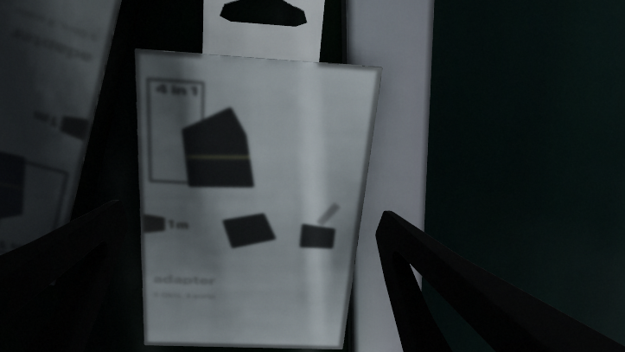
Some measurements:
Operator: In this picture, how far from the camera is the white box at x=258, y=161? [centimeters] Round it. Number only.
Robot: 11
Operator: Determine whether the spot at x=208, y=214 is located at a distance greater than 21 cm from the camera. Write 1 for yes and 0 for no.
Robot: 0
Operator: Need to know the nearer one: the spot at x=349, y=146 or the spot at x=199, y=55.
Robot: spot at x=199, y=55
Operator: I'd like the distance from the camera to the spot at x=95, y=2. [centimeters] Round it. Number only.
Robot: 8
Operator: Distance of the spot at x=142, y=189 relative to the white box at x=258, y=161? [centimeters] Round it. Number only.
Robot: 5
Operator: does the spot at x=142, y=189 sit further than 22 cm away from the lens
Write 1 for yes and 0 for no.
Robot: 0
